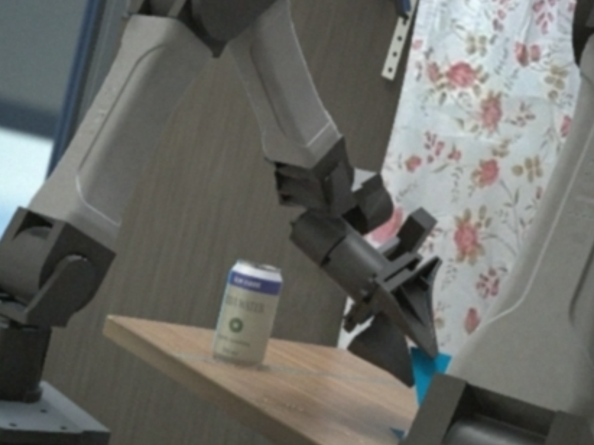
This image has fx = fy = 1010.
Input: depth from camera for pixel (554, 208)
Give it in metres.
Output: ~0.46 m
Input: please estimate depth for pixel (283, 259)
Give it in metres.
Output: ~2.91 m
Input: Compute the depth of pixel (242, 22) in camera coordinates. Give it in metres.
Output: ~0.87 m
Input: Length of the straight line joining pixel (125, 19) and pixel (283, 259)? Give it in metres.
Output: ~0.82 m
